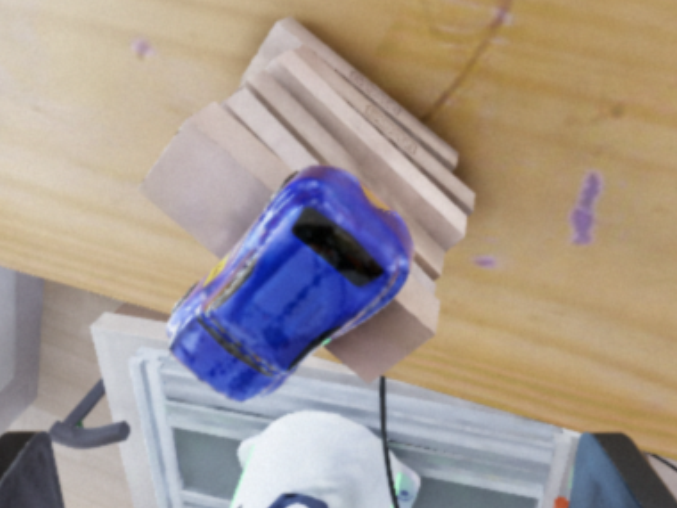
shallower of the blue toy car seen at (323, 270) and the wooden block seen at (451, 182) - the blue toy car
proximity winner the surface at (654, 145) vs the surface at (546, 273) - the surface at (654, 145)
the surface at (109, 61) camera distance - 22.1 centimetres
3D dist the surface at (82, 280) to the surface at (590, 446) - 24.7 centimetres
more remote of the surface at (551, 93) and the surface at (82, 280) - the surface at (82, 280)
